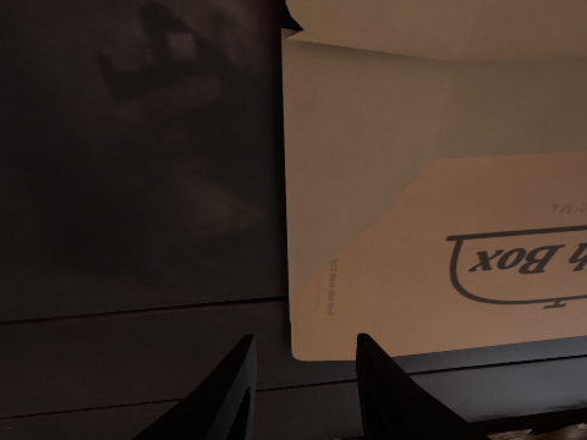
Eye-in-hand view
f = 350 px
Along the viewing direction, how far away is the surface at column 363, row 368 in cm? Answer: 10
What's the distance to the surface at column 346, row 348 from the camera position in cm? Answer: 18
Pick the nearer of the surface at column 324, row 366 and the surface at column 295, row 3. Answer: surface at column 295, row 3
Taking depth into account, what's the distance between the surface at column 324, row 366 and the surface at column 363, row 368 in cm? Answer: 11
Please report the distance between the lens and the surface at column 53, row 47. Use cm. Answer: 9
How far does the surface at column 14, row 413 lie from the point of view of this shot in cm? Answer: 20
